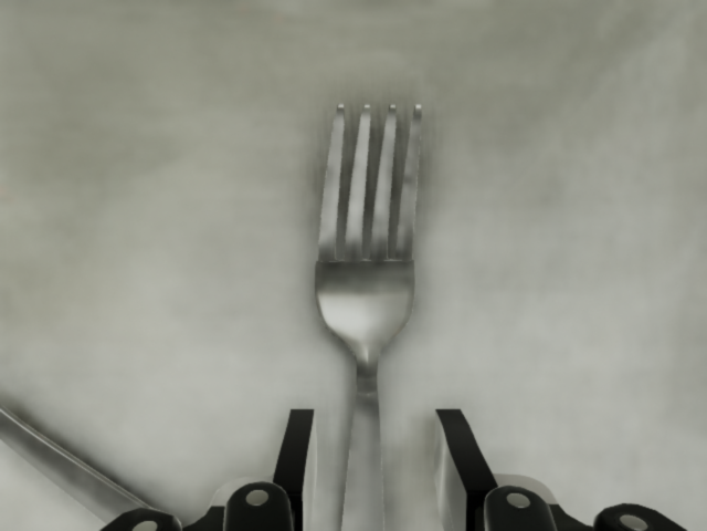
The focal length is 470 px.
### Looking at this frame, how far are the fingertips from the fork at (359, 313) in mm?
approx 37 mm

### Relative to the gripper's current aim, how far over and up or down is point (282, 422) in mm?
Move 28 mm to the left and 0 mm up.

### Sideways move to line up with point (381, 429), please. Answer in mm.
Approximately 3 mm to the right.

